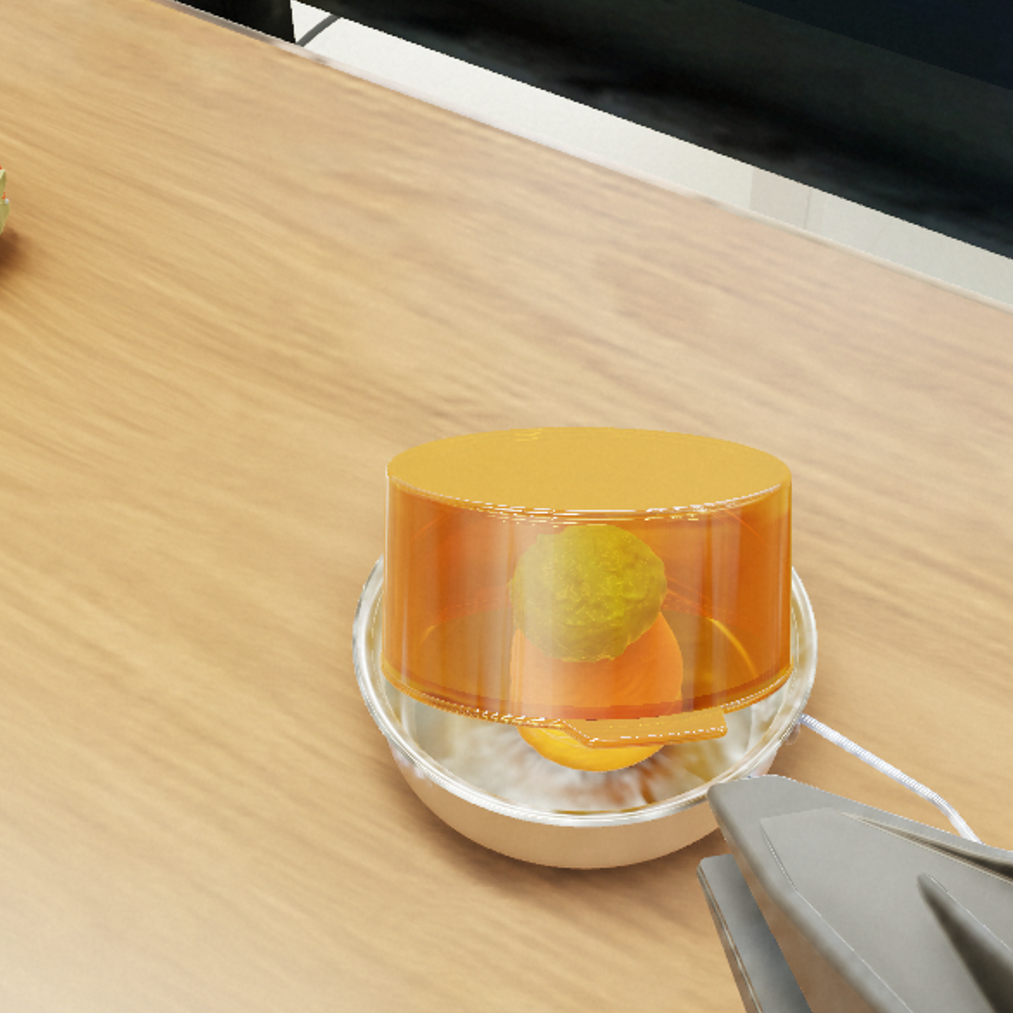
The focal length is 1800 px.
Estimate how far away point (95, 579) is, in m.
0.41
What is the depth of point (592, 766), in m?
0.38
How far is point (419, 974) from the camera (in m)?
0.35
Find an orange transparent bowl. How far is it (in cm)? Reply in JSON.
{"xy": [512, 619], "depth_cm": 32.4}
